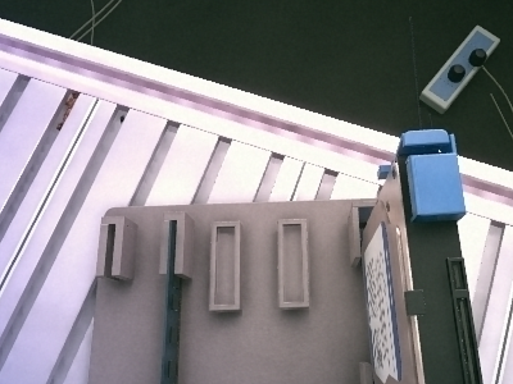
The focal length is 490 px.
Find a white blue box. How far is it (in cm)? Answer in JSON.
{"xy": [449, 81], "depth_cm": 122.6}
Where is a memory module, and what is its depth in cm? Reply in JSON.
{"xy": [173, 336], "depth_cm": 28.8}
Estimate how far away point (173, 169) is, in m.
0.343
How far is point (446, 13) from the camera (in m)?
1.325
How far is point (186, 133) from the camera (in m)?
0.352
